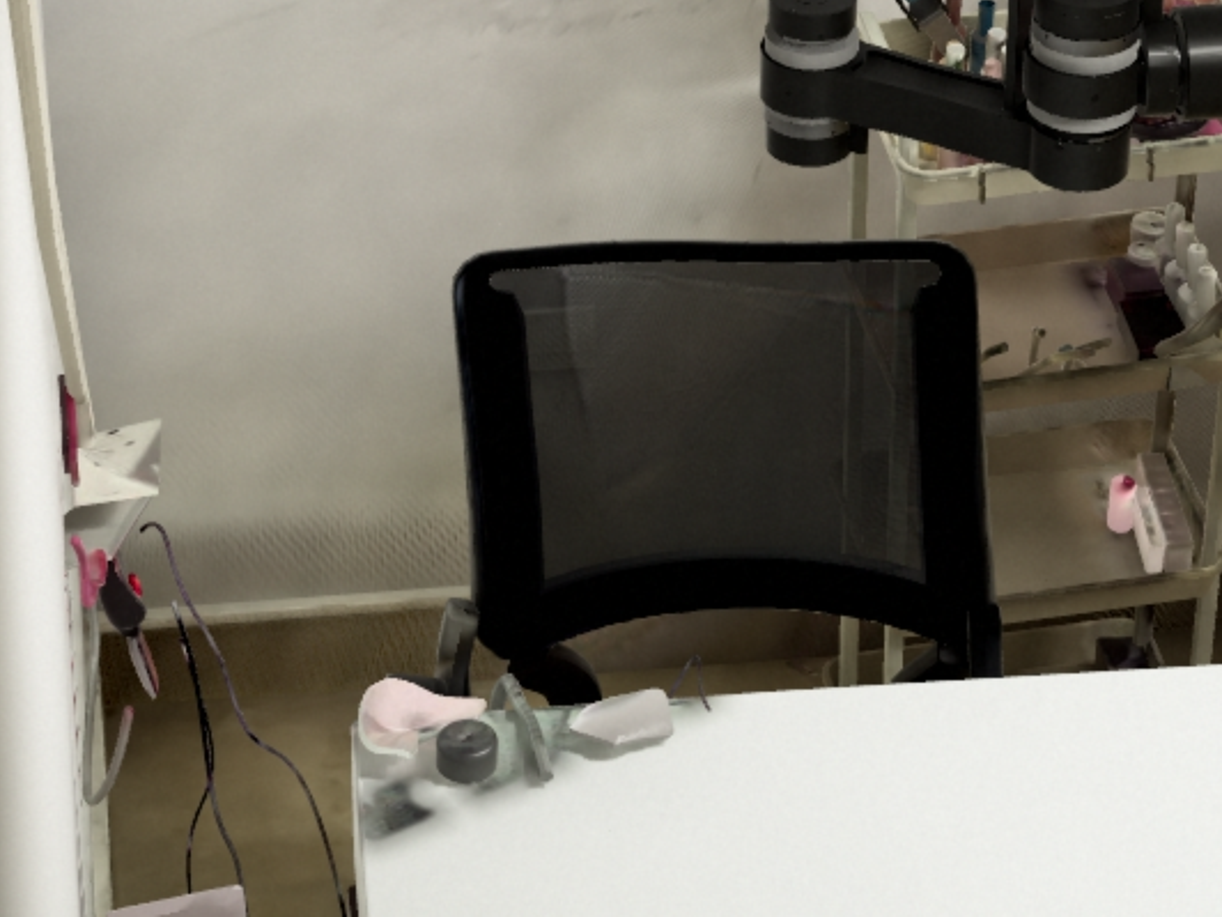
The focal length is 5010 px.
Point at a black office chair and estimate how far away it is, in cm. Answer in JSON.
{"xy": [814, 483], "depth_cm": 450.2}
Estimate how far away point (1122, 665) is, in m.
5.160
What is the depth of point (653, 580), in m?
4.511
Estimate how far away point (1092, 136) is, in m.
4.046
